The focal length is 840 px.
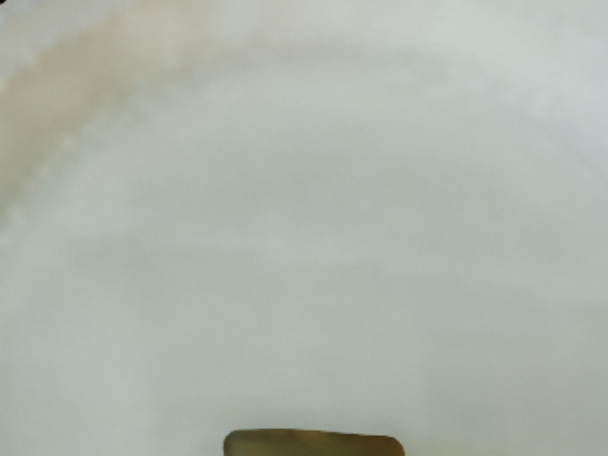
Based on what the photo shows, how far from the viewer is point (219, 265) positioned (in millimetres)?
209

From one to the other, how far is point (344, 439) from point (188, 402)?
0.187 ft

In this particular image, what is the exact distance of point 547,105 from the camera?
21.8 centimetres

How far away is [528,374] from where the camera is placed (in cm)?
20.3

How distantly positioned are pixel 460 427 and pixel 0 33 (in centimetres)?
14.6

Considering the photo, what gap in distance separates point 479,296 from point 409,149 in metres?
0.041

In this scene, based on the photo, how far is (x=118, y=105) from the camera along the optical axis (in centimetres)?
21.8

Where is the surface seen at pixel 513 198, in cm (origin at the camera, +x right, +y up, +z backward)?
(5.2, 0.7, -21.4)

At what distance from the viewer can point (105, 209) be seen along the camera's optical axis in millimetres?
212

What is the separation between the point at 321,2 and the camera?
0.710 feet

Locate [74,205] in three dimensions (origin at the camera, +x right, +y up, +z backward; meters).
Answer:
(-0.059, 0.006, -0.213)

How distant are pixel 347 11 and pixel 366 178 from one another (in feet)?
0.145

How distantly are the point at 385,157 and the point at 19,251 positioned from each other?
9.6 centimetres

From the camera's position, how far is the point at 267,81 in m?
0.222

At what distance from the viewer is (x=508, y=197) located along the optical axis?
0.703 ft

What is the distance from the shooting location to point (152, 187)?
8.43 inches

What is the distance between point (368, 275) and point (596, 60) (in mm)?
77

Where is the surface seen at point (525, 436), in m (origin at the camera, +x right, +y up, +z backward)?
(0.051, -0.048, -0.199)
